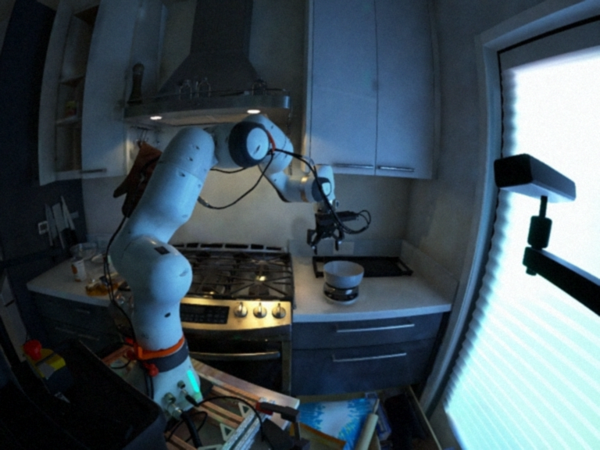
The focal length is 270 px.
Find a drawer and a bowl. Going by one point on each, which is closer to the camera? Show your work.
Drawer: pixel (373, 360), depth ≈ 110.1 cm
Bowl: pixel (342, 269), depth ≈ 123.8 cm
Depths: 110.1 < 123.8
Closer: drawer
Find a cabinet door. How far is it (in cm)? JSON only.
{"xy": [95, 101], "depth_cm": 102.4}
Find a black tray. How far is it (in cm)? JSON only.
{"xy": [380, 269], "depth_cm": 136.8}
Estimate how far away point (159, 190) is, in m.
0.454
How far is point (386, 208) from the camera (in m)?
1.578
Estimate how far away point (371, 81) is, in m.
1.092
